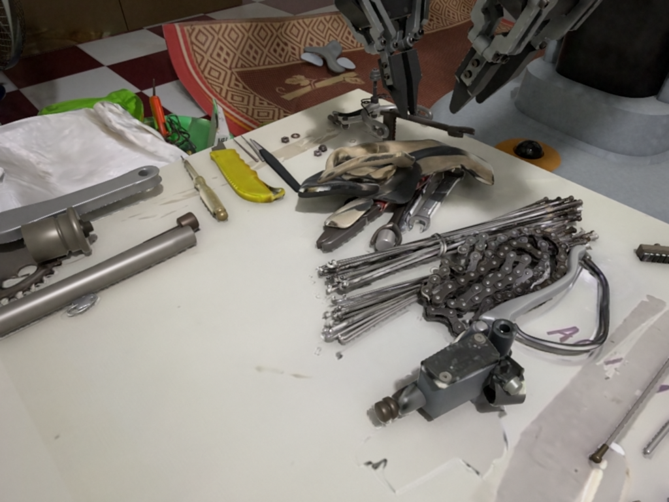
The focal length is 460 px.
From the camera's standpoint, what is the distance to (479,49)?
0.29m

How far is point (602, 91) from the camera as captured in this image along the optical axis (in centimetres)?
65.6

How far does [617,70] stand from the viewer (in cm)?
62.9

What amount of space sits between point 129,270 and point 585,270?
0.44 m

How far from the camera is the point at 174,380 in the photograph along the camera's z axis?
35.8cm

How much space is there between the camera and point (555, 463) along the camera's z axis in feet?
1.01

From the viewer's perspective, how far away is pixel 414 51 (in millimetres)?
423

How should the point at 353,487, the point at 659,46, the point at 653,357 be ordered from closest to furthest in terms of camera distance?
the point at 353,487 → the point at 653,357 → the point at 659,46

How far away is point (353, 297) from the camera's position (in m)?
0.41

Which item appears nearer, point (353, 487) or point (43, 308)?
point (353, 487)

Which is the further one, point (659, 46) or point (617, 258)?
point (659, 46)

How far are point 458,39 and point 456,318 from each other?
1.82 m

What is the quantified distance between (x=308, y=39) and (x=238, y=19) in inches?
10.84

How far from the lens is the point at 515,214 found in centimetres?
47.6

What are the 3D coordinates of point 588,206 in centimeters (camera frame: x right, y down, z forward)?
(28.6, -5.0, 51.5)

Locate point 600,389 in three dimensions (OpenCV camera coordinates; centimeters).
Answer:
(20.3, 10.5, 34.8)

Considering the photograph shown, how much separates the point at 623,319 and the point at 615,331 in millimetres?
19
